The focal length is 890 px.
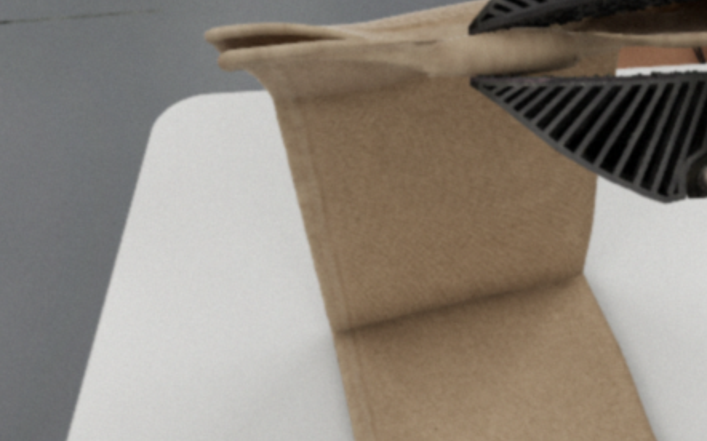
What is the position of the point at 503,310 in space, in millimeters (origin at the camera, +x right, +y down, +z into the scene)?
(93, 55, 547)

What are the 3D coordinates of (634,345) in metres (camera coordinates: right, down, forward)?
(0.170, 0.076, 0.528)

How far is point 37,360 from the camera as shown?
5.169 ft

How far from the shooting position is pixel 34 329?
1618mm

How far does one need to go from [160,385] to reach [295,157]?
0.196 m

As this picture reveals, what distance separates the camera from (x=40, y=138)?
1.947 m

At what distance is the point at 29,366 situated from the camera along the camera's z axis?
156.9 centimetres

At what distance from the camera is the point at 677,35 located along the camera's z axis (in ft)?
0.720

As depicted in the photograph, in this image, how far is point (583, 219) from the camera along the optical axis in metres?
0.505

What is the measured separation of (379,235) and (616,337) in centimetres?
16.4

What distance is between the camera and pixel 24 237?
1.766m

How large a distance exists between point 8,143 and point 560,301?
5.422 feet

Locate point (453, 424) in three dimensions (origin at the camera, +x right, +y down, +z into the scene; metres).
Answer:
(0.058, 0.114, 0.505)

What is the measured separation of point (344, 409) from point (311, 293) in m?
0.089

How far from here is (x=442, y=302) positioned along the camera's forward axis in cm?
55.3

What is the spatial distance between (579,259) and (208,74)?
1.581 m

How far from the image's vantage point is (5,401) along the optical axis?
153.1 cm
